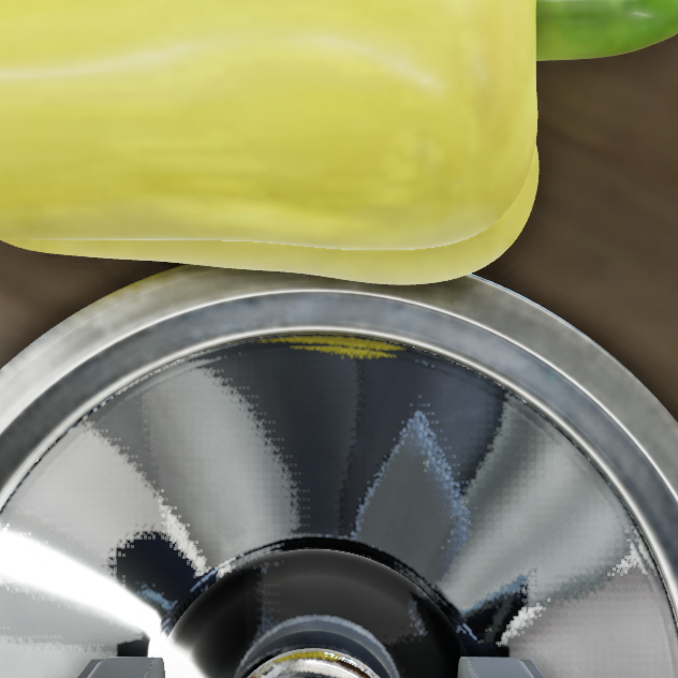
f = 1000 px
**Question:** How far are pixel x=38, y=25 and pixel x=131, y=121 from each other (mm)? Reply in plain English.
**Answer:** Around 10 mm.

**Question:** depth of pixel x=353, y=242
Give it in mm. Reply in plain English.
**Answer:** 81 mm from the camera.

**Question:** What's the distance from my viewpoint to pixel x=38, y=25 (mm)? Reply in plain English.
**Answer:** Approximately 74 mm.

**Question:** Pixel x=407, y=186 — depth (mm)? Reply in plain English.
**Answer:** I'd estimate 72 mm.

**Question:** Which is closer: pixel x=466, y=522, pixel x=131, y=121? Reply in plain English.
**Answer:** Pixel x=131, y=121 is closer.

